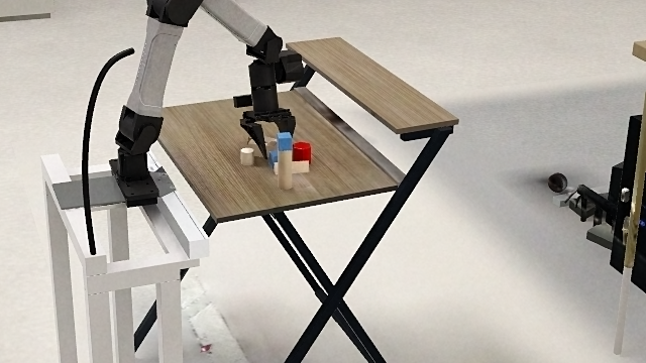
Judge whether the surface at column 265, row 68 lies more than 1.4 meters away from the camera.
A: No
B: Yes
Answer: B
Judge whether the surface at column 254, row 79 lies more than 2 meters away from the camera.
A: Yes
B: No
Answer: A
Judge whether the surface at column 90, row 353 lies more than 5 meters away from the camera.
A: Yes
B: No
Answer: B
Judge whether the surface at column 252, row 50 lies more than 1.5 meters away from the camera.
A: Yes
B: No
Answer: A
